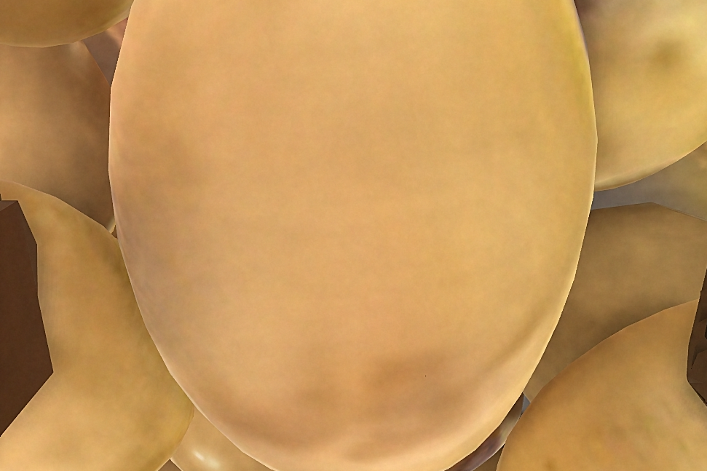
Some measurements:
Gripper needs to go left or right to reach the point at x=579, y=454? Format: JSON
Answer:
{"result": "right"}
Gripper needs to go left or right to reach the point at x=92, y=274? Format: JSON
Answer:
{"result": "left"}
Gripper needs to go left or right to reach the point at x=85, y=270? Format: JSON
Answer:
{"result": "left"}
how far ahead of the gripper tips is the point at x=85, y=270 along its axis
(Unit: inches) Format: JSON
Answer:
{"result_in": 0.9}
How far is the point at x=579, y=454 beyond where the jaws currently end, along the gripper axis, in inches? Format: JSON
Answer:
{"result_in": 0.3}
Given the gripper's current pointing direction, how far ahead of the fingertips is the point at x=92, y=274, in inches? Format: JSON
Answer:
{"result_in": 0.9}
